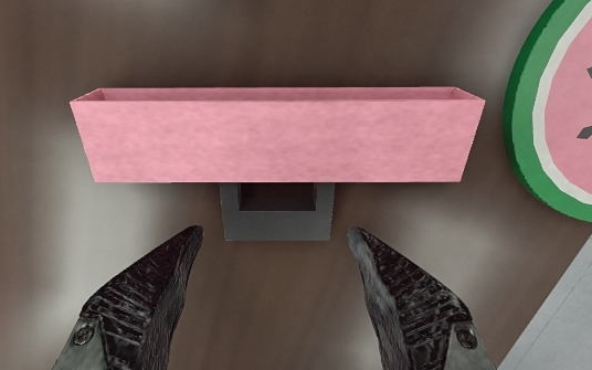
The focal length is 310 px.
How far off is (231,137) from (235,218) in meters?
0.044

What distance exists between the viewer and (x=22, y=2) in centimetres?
11.6

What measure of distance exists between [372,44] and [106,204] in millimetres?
151

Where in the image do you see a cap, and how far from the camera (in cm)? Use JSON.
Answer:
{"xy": [265, 130], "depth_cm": 11.9}

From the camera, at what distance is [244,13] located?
124mm

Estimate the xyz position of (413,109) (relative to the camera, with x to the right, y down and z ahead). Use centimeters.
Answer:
(4.4, -2.9, 11.8)

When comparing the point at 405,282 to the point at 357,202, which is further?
the point at 357,202

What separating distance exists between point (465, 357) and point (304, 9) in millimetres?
134

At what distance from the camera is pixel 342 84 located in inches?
5.44

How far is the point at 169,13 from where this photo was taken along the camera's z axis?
12.1 cm

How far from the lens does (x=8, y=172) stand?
143mm

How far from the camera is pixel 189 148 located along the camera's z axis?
0.120 m

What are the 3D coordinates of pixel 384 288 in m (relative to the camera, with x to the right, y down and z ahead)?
(0.030, 0.035, 0.110)

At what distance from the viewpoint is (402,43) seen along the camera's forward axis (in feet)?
0.437

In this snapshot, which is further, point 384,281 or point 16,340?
point 16,340

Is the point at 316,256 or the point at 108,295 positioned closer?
the point at 108,295

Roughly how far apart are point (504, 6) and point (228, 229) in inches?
6.10

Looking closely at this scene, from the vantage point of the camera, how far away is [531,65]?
0.134m
